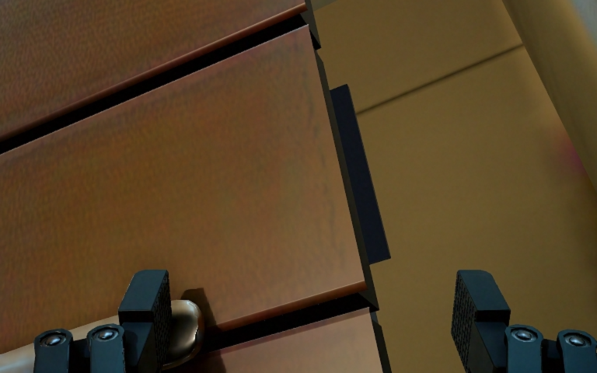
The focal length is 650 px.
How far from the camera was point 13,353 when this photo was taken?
17.7 cm

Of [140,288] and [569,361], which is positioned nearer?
[569,361]

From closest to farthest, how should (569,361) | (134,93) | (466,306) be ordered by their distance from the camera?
(569,361), (466,306), (134,93)

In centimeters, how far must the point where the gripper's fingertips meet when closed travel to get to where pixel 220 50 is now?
8.8

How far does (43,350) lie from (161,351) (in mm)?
29

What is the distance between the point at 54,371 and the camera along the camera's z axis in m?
0.121

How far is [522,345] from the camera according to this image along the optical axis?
0.421 ft

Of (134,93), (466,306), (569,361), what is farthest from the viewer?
(134,93)

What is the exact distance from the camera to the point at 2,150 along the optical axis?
8.99 inches

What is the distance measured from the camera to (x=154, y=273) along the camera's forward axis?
155 mm

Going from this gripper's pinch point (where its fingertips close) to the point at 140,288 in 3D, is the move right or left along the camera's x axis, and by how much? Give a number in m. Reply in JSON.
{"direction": "left", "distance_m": 0.040}

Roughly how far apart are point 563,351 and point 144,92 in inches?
5.82

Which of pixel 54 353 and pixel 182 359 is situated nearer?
pixel 54 353

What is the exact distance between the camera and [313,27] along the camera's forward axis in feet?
0.678

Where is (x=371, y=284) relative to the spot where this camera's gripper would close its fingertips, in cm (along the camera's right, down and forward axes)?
(1.5, -0.4, 0.9)

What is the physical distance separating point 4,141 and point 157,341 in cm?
11.8

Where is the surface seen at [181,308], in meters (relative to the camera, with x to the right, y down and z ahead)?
(-0.029, 0.031, 0.162)

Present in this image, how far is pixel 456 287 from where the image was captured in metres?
0.157

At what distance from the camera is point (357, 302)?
15.8 cm

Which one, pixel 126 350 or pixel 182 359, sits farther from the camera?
pixel 182 359

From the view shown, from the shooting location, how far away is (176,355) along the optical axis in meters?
0.157

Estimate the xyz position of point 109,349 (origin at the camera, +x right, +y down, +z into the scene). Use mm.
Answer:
(-37, 32, 127)

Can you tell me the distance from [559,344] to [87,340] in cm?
9.5

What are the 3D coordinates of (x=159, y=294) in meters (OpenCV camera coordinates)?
(-0.031, 0.024, 0.147)

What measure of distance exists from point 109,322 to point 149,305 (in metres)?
0.032

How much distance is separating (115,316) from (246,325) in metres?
0.036

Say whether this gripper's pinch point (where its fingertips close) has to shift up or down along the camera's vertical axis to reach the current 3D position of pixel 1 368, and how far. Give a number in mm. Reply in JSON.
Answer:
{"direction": "down", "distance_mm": 20}
